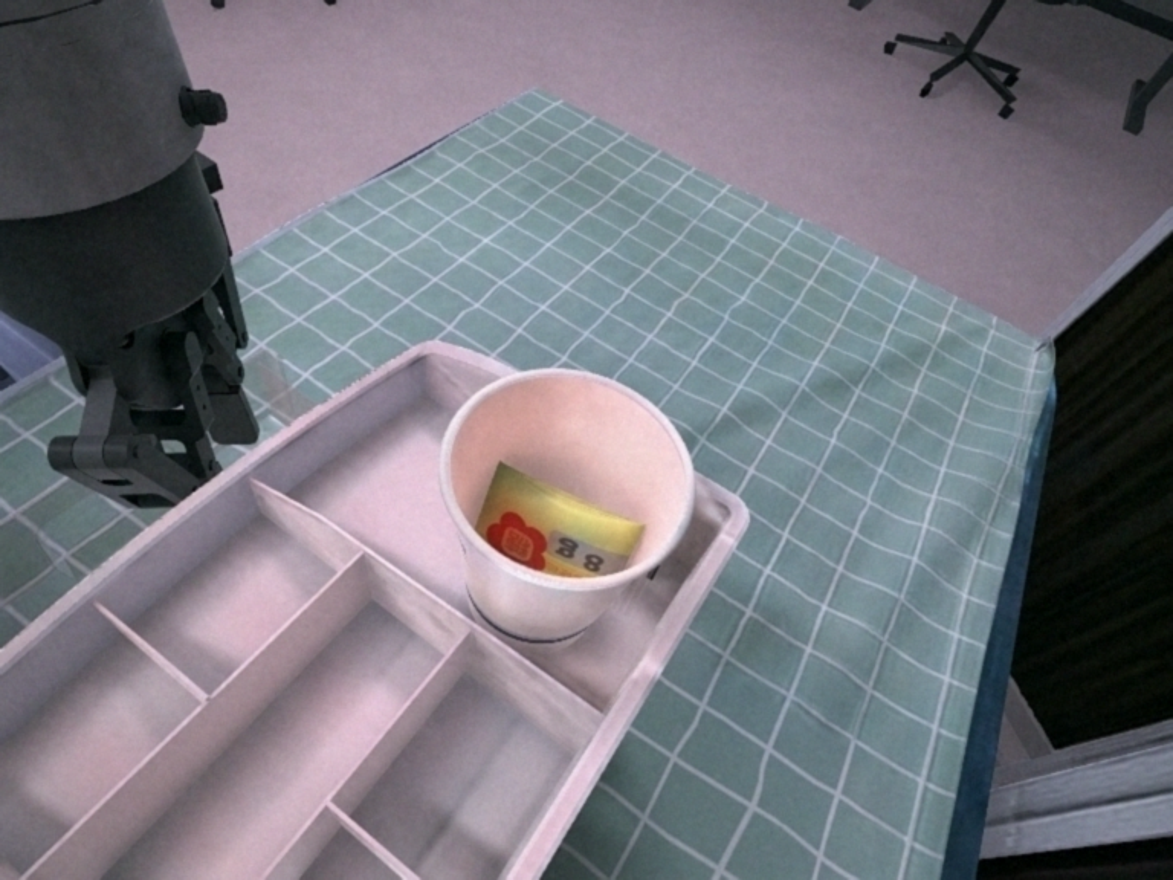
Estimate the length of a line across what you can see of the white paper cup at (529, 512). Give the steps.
True size: about 7.9 cm
Opposite edges: (464, 571), (651, 403)
Size in the image = sqrt((651 - 464)^2 + (571 - 403)^2) = 251 px
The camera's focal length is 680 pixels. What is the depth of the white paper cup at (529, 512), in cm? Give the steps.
Distance = focal length * true size / size in the image = 680 * 7.9 / 251 = 21.4 cm
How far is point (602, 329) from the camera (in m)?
0.632
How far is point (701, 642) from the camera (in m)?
0.468
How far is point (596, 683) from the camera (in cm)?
24.9
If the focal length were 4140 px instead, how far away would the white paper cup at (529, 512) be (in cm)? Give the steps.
Distance = focal length * true size / size in the image = 4140 * 7.9 / 251 = 130.3 cm
